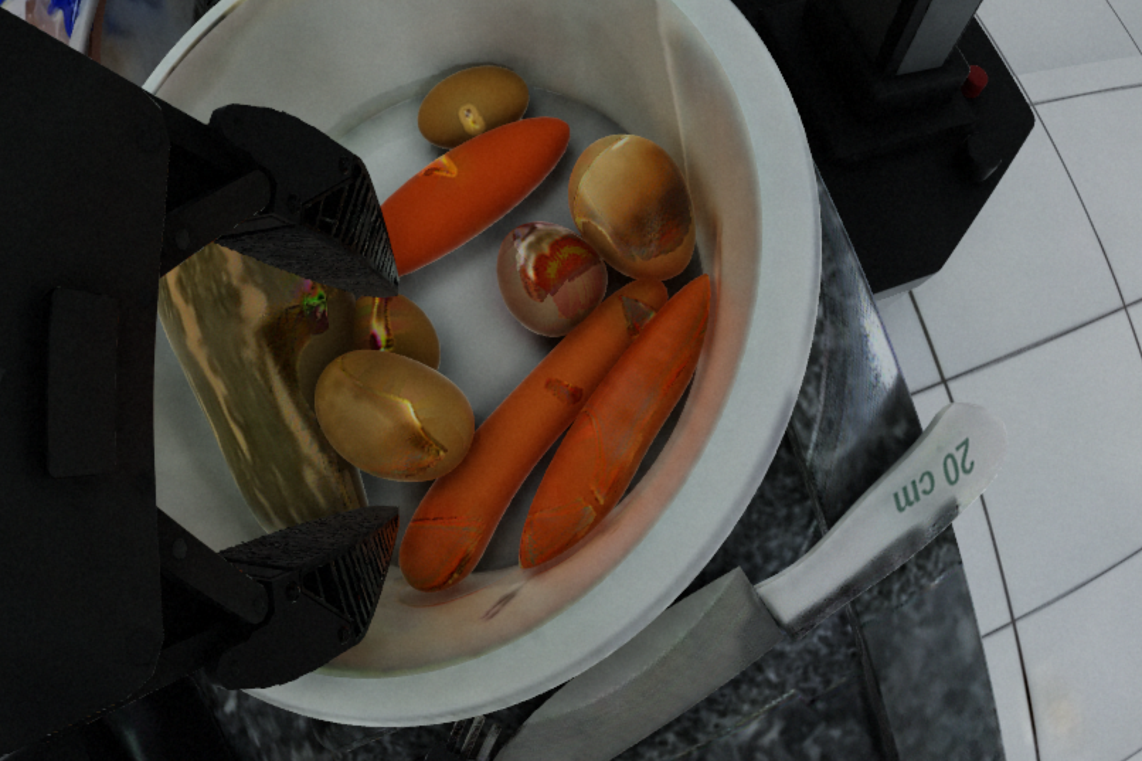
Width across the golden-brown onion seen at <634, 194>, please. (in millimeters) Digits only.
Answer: 42
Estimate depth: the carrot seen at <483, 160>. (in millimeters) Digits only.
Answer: 209
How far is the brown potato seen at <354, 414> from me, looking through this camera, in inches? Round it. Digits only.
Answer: 7
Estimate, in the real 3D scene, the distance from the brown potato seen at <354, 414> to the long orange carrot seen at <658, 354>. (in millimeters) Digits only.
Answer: 98
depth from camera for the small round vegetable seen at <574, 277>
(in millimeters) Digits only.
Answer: 198
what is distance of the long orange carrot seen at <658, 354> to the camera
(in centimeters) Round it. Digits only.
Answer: 20
